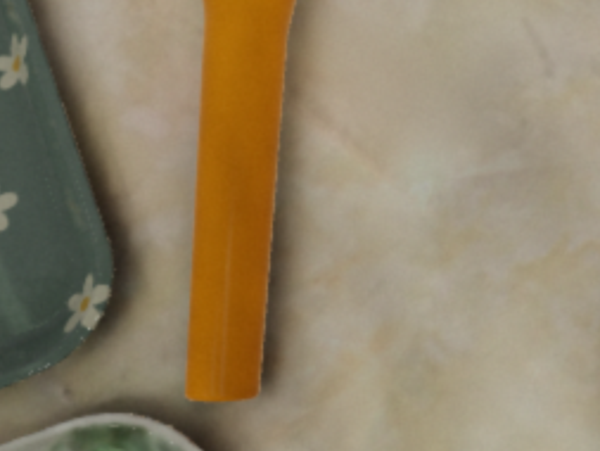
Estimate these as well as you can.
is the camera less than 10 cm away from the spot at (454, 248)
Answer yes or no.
no
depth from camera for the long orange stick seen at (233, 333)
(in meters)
About 0.202 m from the camera.
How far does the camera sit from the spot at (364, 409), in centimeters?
The depth is 20.5 cm.
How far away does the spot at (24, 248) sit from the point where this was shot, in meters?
That's 0.265 m.
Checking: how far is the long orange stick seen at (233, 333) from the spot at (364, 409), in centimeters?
It's about 6.6 cm.
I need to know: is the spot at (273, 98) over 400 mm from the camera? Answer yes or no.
no
